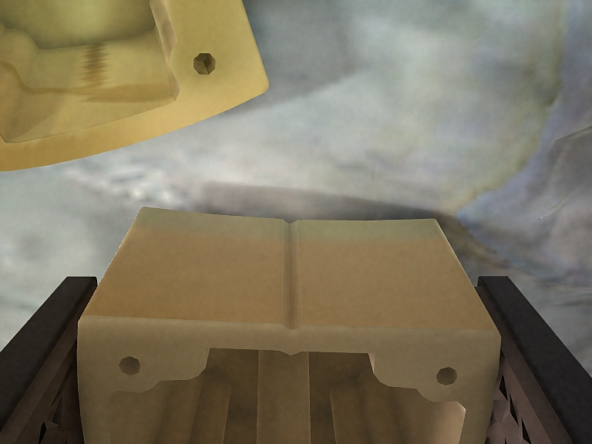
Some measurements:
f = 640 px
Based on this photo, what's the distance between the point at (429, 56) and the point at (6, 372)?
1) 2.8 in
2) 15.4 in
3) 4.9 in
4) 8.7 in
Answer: 1
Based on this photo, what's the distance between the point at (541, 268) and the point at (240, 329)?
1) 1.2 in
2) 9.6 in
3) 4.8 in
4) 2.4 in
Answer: 4
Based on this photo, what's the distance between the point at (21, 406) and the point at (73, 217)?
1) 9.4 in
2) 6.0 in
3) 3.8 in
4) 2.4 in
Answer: 4
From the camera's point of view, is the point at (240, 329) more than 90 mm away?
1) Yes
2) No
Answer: 2
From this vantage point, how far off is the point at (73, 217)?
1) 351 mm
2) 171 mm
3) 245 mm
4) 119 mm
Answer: 4
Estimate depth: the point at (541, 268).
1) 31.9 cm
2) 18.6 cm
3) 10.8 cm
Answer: 3
